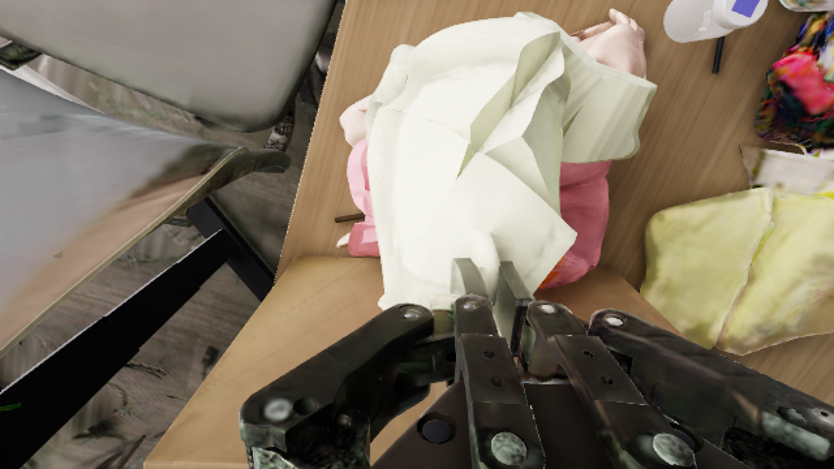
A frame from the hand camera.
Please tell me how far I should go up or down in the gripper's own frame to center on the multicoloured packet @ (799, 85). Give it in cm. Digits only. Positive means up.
8.2
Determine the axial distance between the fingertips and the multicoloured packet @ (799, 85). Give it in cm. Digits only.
22.3
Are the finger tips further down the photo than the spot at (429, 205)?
yes
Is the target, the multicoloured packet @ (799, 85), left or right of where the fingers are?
right
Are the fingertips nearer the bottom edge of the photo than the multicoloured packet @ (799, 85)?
yes
